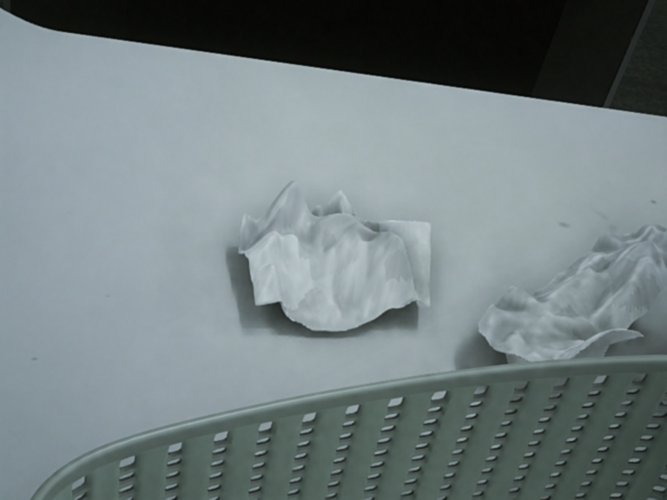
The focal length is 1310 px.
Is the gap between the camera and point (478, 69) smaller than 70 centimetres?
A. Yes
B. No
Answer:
B
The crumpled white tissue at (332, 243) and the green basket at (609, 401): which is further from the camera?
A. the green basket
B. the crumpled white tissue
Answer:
B
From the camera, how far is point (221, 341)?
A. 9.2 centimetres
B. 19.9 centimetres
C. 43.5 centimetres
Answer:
C
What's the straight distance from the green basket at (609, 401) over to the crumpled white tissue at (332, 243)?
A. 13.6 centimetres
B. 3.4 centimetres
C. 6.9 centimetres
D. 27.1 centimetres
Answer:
A
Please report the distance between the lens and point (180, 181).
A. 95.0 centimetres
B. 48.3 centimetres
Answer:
B
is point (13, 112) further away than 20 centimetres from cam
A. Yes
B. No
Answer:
A
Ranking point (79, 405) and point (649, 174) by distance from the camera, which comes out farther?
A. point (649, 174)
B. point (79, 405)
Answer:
A
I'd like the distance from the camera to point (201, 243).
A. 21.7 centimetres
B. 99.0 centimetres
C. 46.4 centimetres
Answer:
C
